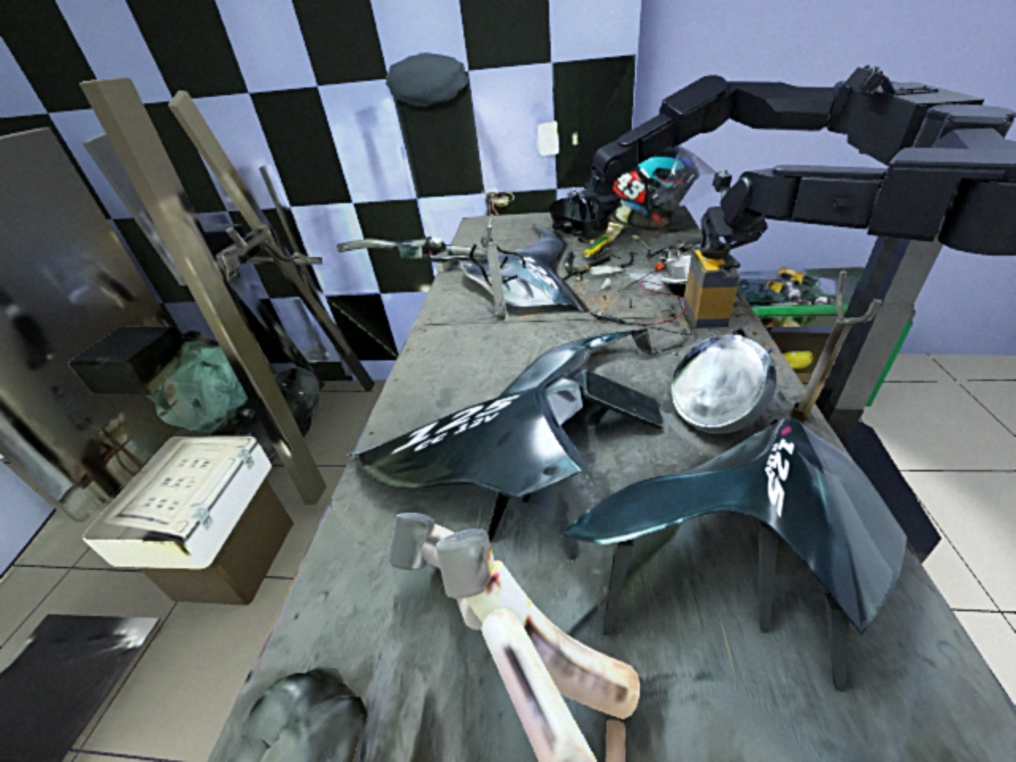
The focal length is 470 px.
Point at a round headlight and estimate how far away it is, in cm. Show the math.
Pixel: (715, 402)
Edge pixels: (671, 384), (776, 384)
Apparent size = 776 - 671 = 105 px
Real size ≈ 16.2 cm
Depth = focal length * real size / apparent size = 470 * 16.2 / 105 = 72.5 cm
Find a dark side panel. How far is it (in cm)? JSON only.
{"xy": [834, 523], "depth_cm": 53.0}
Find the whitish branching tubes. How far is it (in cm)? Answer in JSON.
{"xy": [562, 664], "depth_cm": 43.0}
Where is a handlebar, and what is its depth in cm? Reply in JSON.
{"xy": [442, 261], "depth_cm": 134.6}
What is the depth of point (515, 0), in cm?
160.7
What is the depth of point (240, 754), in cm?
45.2
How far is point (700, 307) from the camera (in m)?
0.985
